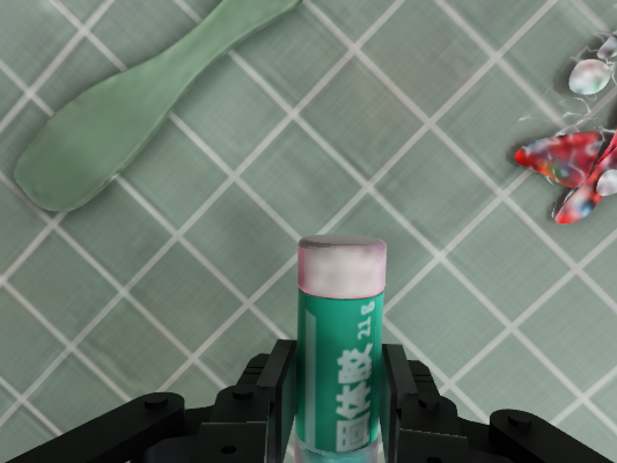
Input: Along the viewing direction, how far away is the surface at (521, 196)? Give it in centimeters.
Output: 21 cm
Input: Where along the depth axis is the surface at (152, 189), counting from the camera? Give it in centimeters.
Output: 23 cm
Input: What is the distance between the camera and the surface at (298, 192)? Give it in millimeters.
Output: 219 mm
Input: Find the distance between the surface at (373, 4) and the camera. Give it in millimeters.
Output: 207 mm
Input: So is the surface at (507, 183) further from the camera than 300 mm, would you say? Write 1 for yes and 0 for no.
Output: 0
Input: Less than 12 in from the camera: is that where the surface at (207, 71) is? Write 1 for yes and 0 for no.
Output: 1
